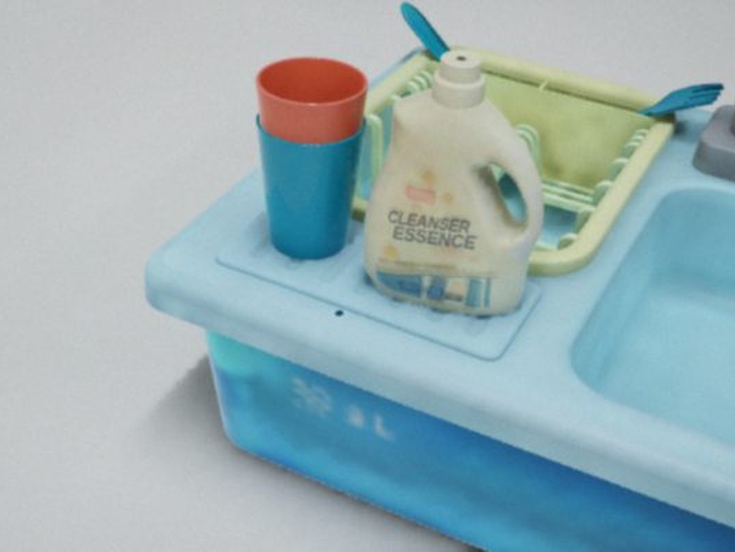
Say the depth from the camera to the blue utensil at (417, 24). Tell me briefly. About 578 millimetres.
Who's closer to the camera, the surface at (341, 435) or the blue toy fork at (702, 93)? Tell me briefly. Going with the surface at (341, 435).
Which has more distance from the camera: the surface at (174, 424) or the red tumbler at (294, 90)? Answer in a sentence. The surface at (174, 424) lies farther out.
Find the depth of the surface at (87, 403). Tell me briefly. Approximately 508 millimetres.
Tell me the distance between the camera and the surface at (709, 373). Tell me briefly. About 482 millimetres.
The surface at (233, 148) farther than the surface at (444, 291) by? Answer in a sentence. The surface at (233, 148) is 310 millimetres farther back.
